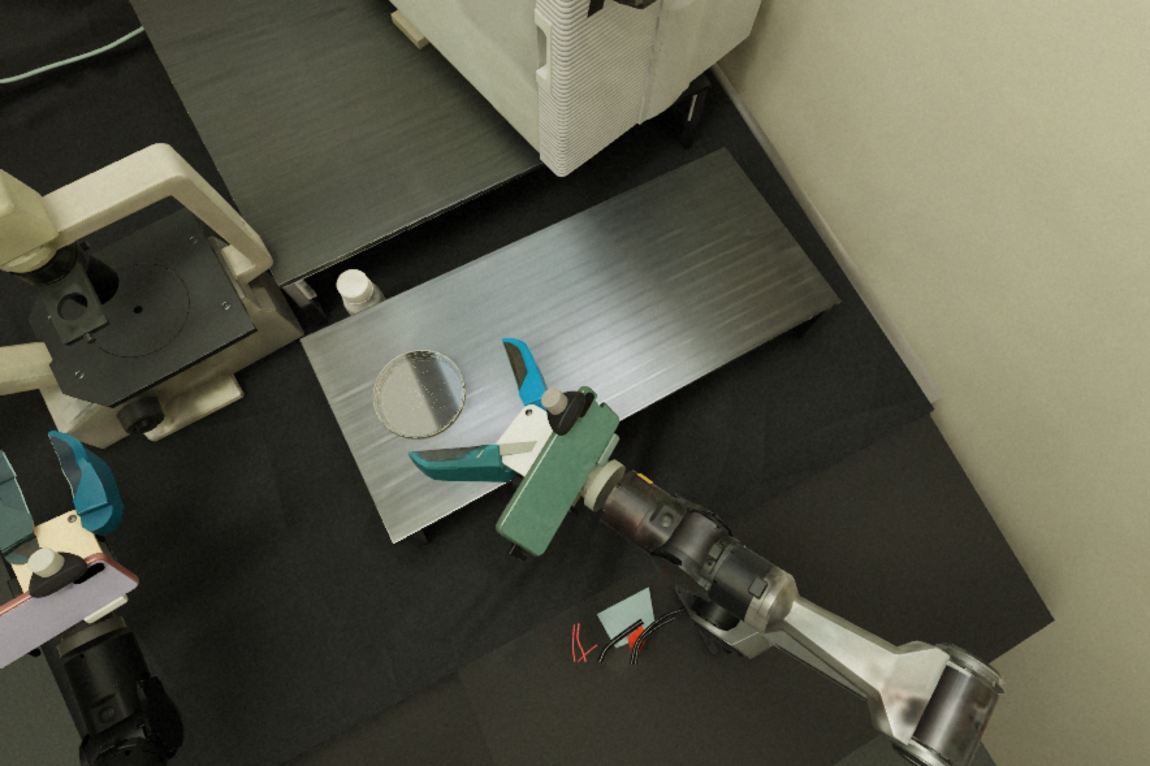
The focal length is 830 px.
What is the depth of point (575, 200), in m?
1.228
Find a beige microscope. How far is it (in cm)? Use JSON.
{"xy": [171, 364], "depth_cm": 90.2}
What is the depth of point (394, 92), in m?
1.068
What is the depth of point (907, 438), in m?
1.168
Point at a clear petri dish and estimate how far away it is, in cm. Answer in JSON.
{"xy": [426, 397], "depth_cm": 93.4}
